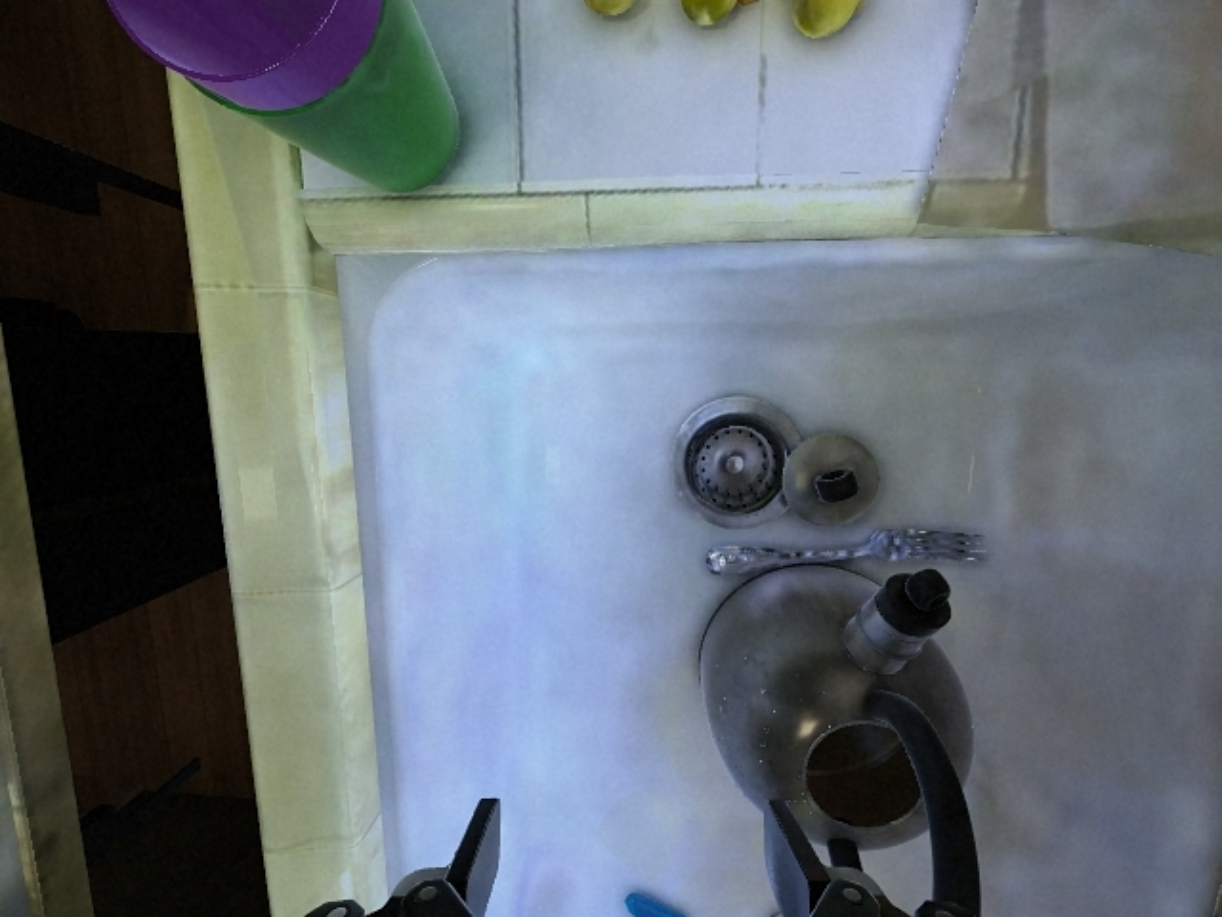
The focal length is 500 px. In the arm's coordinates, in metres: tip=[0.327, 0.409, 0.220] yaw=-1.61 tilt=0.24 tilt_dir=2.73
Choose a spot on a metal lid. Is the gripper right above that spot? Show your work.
Metal lid: at (846, 478)
Where the gripper would land: (645, 546)
Error right in the picture: about 0.149 m
Error up in the picture: about 0.074 m
Picture right, in the arm's axes = (cos(yaw), sin(yaw)) = (cos(-1.61), sin(-1.61)) = (-0.039, -0.999)
Picture up, in the arm's axes = (-sin(yaw), cos(yaw)) = (0.999, -0.039)
Move = error right * picture right + error up * picture up = 0.149 * (-0.039, -0.999) + 0.074 * (0.999, -0.039) = (0.068, -0.152) m
New position = tip + move = (0.327, 0.409) + (0.068, -0.152) = (0.395, 0.257) m
Length of the move = sqrt(0.068^2 + (-0.152)^2) = 0.167 m
Lined up (within 0.02 m)? 0.167 >= 0.02, so no
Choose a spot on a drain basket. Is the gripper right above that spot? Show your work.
Drain basket: at (751, 465)
Where the gripper would land: (645, 546)
Error right in the picture: about 0.093 m
Error up in the picture: about 0.072 m
Picture right, in the arm's axes = (cos(yaw), sin(yaw)) = (cos(-1.61), sin(-1.61)) = (-0.039, -0.999)
Picture up, in the arm's axes = (-sin(yaw), cos(yaw)) = (0.999, -0.039)
Move = error right * picture right + error up * picture up = 0.093 * (-0.039, -0.999) + 0.072 * (0.999, -0.039) = (0.068, -0.096) m
New position = tip + move = (0.327, 0.409) + (0.068, -0.096) = (0.395, 0.313) m
Length of the move = sqrt(0.068^2 + (-0.096)^2) = 0.118 m
Lined up (within 0.02 m)? 0.118 >= 0.02, so no
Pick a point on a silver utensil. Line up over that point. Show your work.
Silver utensil: at (724, 562)
Where the gripper would land: (645, 546)
Error right in the picture: about 0.069 m
Error up in the picture: about -0.011 m
Picture right, in the arm's axes = (cos(yaw), sin(yaw)) = (cos(-1.61), sin(-1.61)) = (-0.039, -0.999)
Picture up, in the arm's axes = (-sin(yaw), cos(yaw)) = (0.999, -0.039)
Move = error right * picture right + error up * picture up = 0.069 * (-0.039, -0.999) + (-0.011) * (0.999, -0.039) = (-0.014, -0.069) m
New position = tip + move = (0.327, 0.409) + (-0.014, -0.069) = (0.313, 0.340) m
Length of the move = sqrt((-0.014)^2 + (-0.069)^2) = 0.070 m
Lined up to begin with (within 0.02 m)? 0.070 >= 0.02, so no
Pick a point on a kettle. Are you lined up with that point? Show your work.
Kettle: at (862, 767)
Where the gripper would land: (645, 546)
Error right in the picture: about 0.188 m
Error up in the picture: about -0.183 m
Picture right, in the arm's axes = (cos(yaw), sin(yaw)) = (cos(-1.61), sin(-1.61)) = (-0.039, -0.999)
Picture up, in the arm's axes = (-sin(yaw), cos(yaw)) = (0.999, -0.039)
Move = error right * picture right + error up * picture up = 0.188 * (-0.039, -0.999) + (-0.183) * (0.999, -0.039) = (-0.190, -0.181) m
New position = tip + move = (0.327, 0.409) + (-0.190, -0.181) = (0.137, 0.228) m
Length of the move = sqrt((-0.190)^2 + (-0.181)^2) = 0.262 m
Lined up (within 0.02 m)? 0.262 >= 0.02, so no
